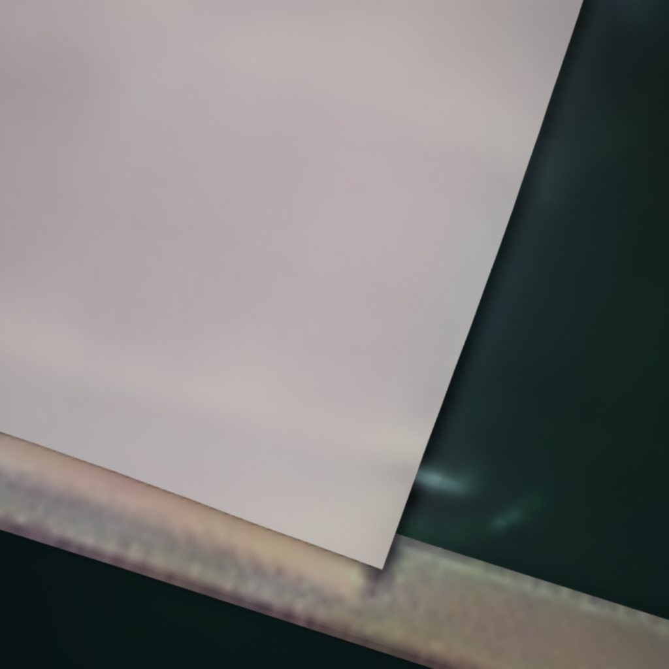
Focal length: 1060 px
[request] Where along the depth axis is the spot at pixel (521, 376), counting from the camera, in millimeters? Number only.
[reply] 375
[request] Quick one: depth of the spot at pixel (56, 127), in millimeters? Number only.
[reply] 379
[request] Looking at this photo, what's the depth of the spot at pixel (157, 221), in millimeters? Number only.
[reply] 375
